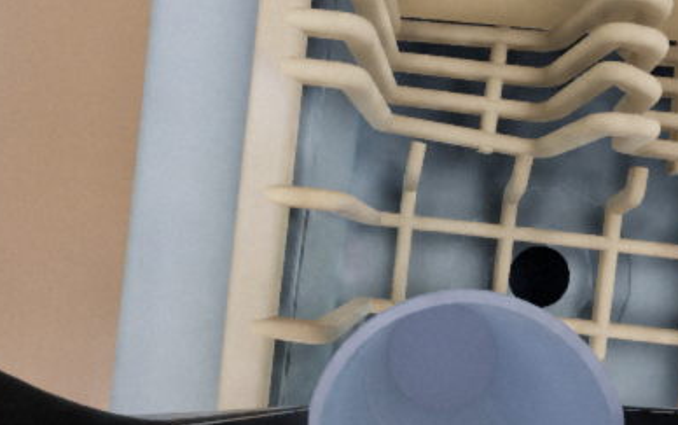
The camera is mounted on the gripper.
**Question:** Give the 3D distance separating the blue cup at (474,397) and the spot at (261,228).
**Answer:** ~80 mm

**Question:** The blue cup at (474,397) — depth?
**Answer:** I'd estimate 152 mm.

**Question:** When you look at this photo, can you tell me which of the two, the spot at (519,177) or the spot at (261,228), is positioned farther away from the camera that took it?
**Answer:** the spot at (519,177)

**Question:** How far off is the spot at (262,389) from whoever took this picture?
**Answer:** Roughly 109 mm.

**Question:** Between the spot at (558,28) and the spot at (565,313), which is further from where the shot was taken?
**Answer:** The spot at (565,313) is further.

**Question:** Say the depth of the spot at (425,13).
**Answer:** 145 mm from the camera.

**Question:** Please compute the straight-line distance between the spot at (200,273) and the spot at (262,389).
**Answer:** About 25 mm, straight-line.

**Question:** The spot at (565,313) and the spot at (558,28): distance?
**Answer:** About 77 mm.

